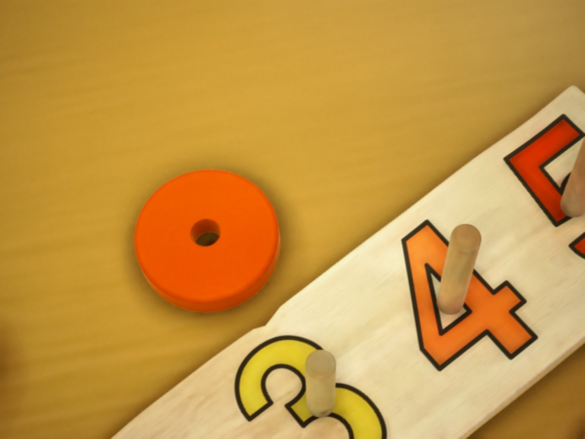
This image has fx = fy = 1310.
The vector from the orange ring at (177, 256) to the spot at (137, 411) has a length of 1.6 in.
The distance of the spot at (416, 113) from the spot at (282, 344) is about 3.1 in.
Measured in 3D, the distance from the spot at (387, 310) to the spot at (535, 81) is 3.3 in.
The distance from the camera to the orange ring at (177, 256) is 13.2 in.
From the lens, the spot at (535, 81) is about 14.3 in away.
The spot at (447, 198) and the spot at (437, 215) are 0.2 in apart.
